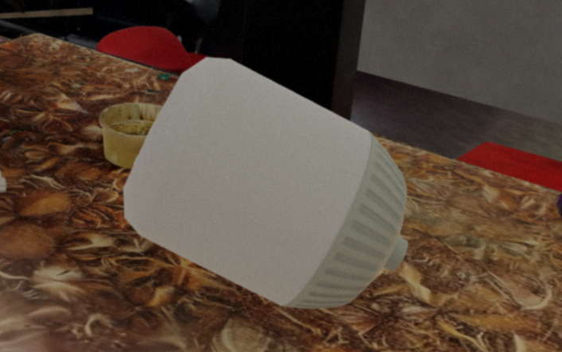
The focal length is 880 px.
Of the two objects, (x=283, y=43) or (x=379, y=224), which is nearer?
(x=379, y=224)

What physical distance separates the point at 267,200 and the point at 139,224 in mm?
83

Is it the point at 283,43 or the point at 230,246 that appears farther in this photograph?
the point at 283,43

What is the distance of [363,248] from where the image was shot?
1.729ft

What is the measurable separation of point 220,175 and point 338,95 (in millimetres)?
892

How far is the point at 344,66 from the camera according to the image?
1.381 metres

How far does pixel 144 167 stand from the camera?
20.28 inches

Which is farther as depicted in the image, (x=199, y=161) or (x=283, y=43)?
(x=283, y=43)

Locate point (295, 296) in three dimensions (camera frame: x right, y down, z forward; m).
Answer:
(0.009, 0.073, 0.541)

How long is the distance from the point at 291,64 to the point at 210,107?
832mm

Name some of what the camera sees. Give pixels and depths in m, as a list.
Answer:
- white round lamp (287, 184): 0.511 m

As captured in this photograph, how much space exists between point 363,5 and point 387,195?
0.926 metres

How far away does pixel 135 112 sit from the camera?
2.596 feet

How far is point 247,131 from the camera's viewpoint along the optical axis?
20.14 inches

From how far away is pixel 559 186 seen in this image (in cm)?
156.0

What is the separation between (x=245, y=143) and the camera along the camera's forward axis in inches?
20.04

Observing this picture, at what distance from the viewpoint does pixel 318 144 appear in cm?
52.4

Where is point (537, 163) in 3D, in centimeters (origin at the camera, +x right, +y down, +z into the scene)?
(47.2, -2.2, 165.3)
